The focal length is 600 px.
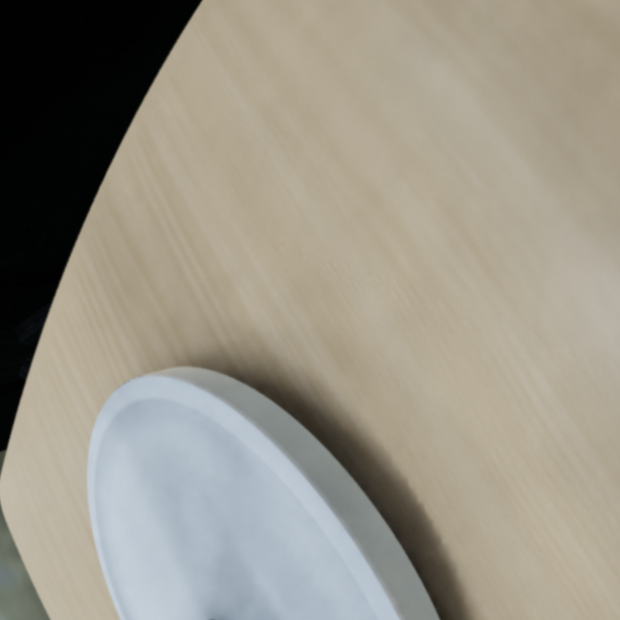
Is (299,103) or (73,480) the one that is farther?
(73,480)

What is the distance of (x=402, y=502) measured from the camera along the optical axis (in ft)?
0.523

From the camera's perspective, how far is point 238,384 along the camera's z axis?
0.600 ft

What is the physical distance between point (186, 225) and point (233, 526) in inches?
4.21

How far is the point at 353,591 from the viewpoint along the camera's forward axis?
14.7 centimetres

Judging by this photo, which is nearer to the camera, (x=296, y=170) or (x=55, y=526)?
(x=296, y=170)

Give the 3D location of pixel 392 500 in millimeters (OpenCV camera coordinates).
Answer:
(23, 53, 162)

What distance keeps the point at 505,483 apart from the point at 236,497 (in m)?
0.084

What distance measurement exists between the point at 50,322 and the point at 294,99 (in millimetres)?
208

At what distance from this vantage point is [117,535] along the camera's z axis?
10.15 inches

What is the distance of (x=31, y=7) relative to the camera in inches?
38.47

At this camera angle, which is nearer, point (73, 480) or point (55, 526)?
point (73, 480)

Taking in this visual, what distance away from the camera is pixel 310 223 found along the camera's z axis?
0.574 feet

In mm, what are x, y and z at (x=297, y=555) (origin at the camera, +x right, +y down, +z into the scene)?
(-5, 70, 162)

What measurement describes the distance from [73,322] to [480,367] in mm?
225

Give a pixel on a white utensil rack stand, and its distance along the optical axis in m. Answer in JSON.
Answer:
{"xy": [210, 592], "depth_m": 0.202}

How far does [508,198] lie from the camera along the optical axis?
132 millimetres

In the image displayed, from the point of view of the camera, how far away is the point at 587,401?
0.398 ft
